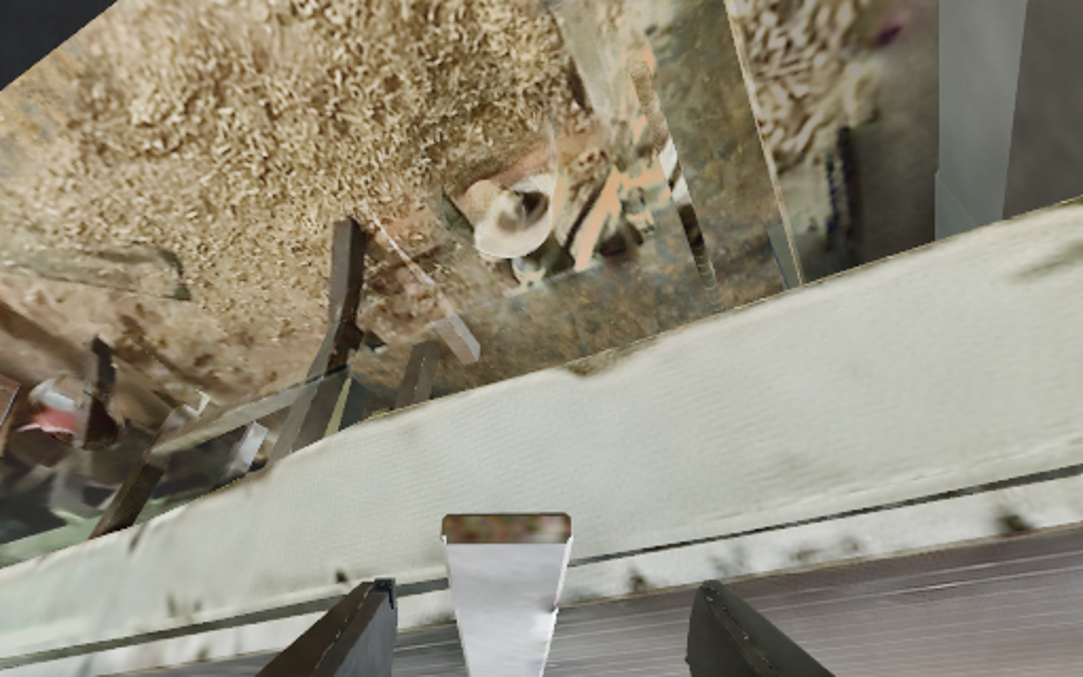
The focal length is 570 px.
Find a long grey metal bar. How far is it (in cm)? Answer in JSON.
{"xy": [515, 568], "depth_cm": 9.5}
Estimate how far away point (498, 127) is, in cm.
93.2
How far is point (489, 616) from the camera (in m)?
0.114
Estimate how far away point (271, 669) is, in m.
0.064
